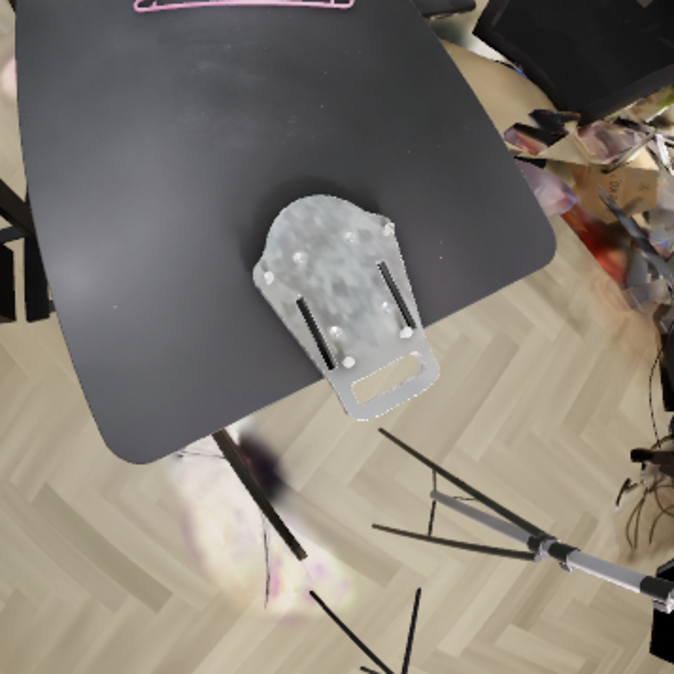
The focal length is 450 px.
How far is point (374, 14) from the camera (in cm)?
67.1
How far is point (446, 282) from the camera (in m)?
0.606
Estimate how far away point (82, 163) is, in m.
0.482
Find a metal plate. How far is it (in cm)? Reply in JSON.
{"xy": [344, 280], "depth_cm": 54.3}
